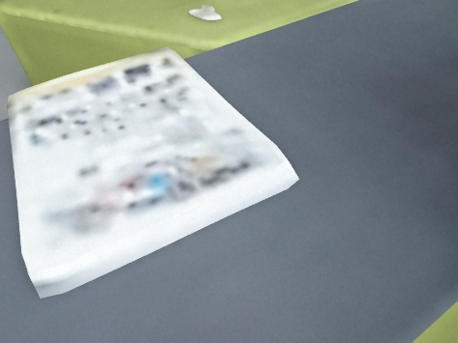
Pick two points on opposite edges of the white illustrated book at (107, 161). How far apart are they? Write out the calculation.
Physical span ≈ 24.6 cm
Opposite edges: (17, 203), (230, 104)
Span in pixels = √((230 - 17)² + (203 - 104)²) = 235 px
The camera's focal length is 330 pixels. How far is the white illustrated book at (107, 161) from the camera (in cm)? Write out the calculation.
Distance = focal length · physical span / span in pixels = 330 · 24.6 / 235 = 34.5 cm
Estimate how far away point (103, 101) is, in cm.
42.7
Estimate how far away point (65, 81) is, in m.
0.472
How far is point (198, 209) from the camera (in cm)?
29.4
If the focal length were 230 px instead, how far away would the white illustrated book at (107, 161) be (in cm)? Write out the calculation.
Distance = focal length · physical span / span in pixels = 230 · 24.6 / 235 = 24.1 cm
